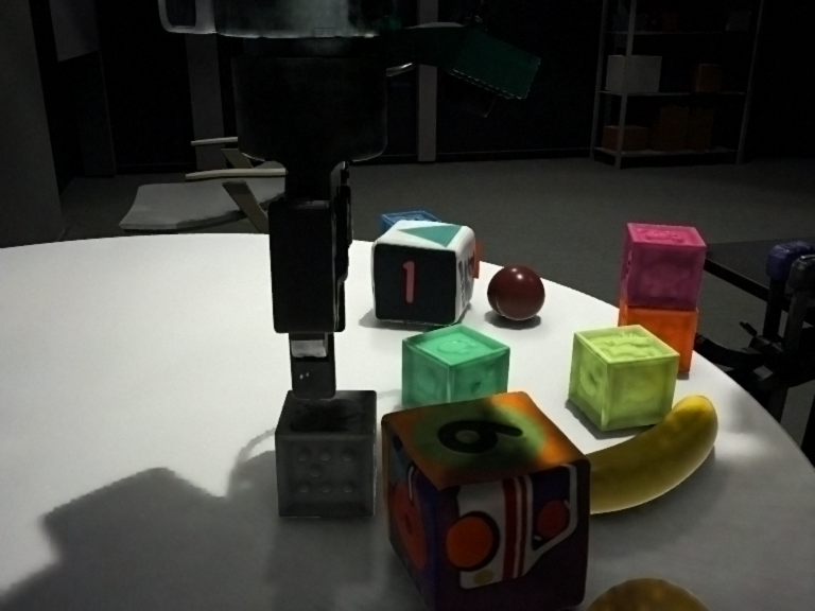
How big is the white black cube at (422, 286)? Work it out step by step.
Physical size ≈ 10.0 cm
Opposite edges: (420, 323), (428, 221)
Size in the image = √((428 - 420)² + (323 - 221)²) = 102 px
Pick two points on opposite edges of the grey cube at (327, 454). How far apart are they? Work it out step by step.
Physical size ≈ 5.6 cm
Opposite edges: (275, 454), (376, 454)
Size in the image = 376 - 275 = 101 px
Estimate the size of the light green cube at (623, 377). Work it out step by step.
Physical size ≈ 7.4 cm
Opposite edges: (570, 372), (675, 382)
Size in the image = √((675 - 570)² + (382 - 372)²) = 105 px
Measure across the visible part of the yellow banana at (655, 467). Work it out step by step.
Physical size ≈ 3.5 cm
Opposite edges: (637, 435), (668, 489)
Size in the image = √((668 - 637)² + (489 - 435)²) = 62 px
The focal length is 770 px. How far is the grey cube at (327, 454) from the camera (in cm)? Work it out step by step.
Depth = focal length · physical size / size in the image = 770 · 5.6 / 101 = 42.7 cm
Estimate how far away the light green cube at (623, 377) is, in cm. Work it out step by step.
Depth = focal length · physical size / size in the image = 770 · 7.4 / 105 = 54.3 cm
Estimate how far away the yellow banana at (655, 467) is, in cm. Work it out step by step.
Depth = focal length · physical size / size in the image = 770 · 3.5 / 62 = 43.5 cm
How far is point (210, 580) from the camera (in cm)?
38.9
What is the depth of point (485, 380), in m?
0.532
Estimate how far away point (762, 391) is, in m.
0.752
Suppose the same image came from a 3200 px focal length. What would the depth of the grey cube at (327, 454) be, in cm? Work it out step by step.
Depth = focal length · physical size / size in the image = 3200 · 5.6 / 101 = 177.4 cm
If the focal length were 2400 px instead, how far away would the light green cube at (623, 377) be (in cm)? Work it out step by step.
Depth = focal length · physical size / size in the image = 2400 · 7.4 / 105 = 169.1 cm
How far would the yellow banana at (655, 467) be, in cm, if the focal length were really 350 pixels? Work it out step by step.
Depth = focal length · physical size / size in the image = 350 · 3.5 / 62 = 19.8 cm
